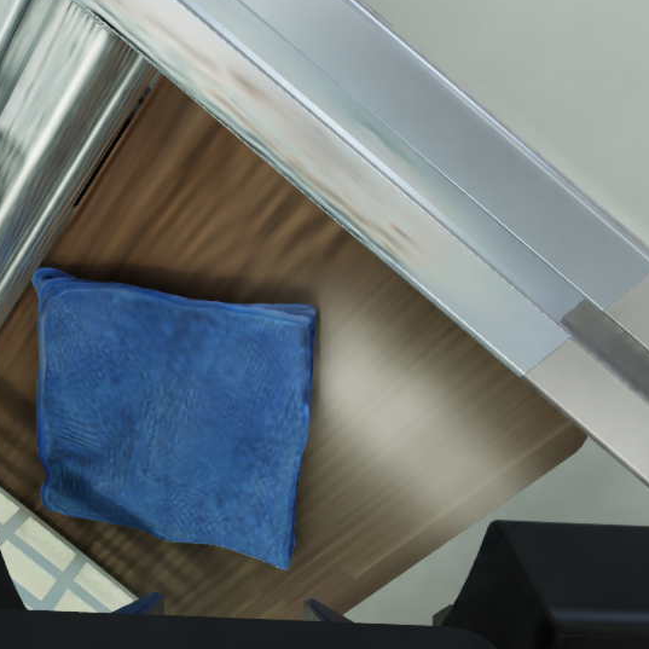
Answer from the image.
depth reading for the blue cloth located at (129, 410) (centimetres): 21.5
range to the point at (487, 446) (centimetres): 20.3
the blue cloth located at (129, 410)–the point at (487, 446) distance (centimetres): 12.1
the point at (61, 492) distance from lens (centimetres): 23.3
